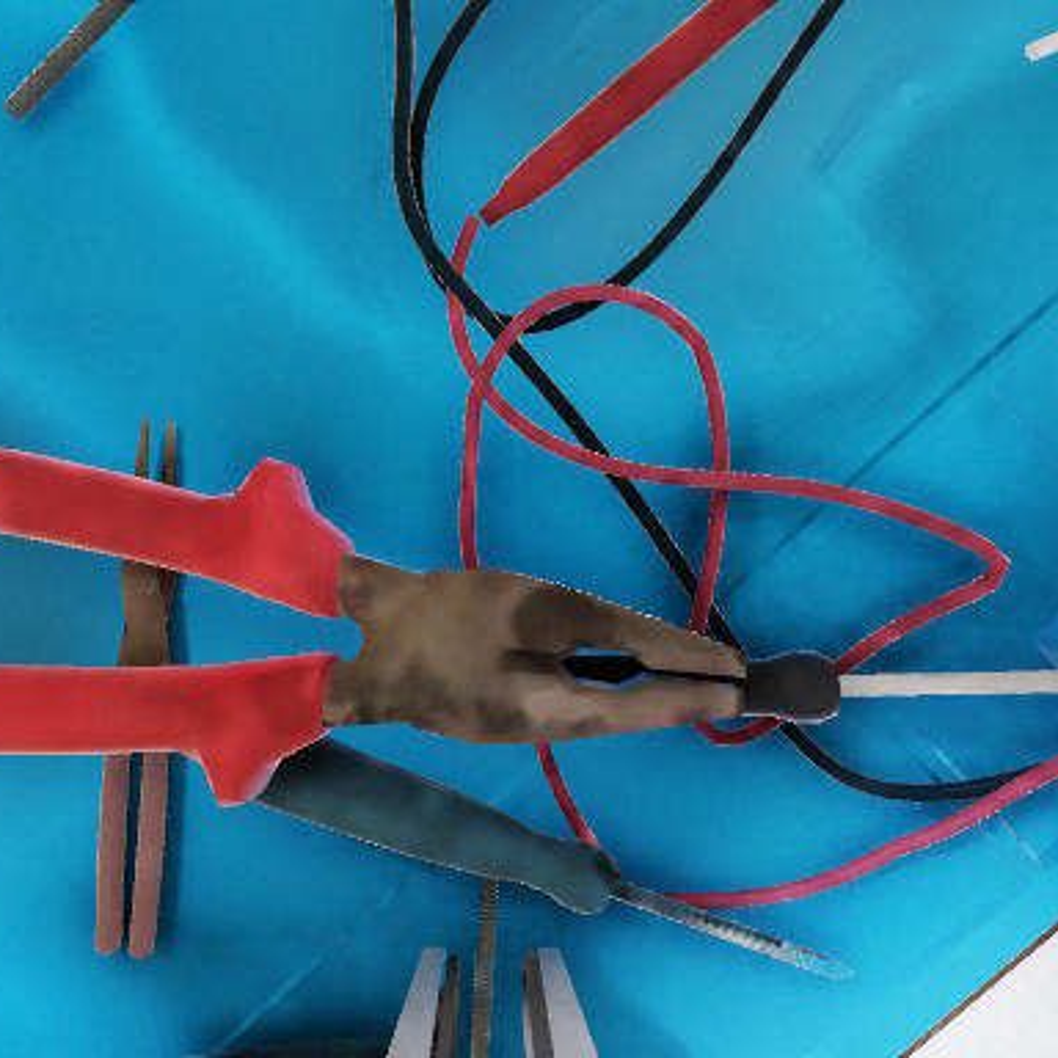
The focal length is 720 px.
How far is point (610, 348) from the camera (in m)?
0.140
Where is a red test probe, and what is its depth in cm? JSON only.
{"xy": [610, 117], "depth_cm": 12.9}
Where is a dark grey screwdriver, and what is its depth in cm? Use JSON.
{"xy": [519, 849], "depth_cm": 13.4}
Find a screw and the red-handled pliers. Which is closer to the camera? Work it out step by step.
Screw: at (489, 938), depth ≈ 14.4 cm
Red-handled pliers: at (420, 668), depth ≈ 11.7 cm
Compare the depths: 11.7 < 14.4
Closer to the camera: red-handled pliers
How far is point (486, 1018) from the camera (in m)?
0.144
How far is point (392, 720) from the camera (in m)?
0.117
